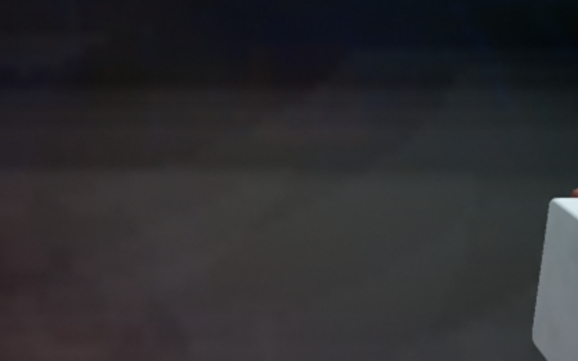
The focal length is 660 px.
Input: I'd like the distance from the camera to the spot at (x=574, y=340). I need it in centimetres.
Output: 6.9 centimetres
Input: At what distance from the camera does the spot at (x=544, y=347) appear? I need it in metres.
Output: 0.076 metres
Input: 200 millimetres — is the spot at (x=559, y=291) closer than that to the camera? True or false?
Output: True
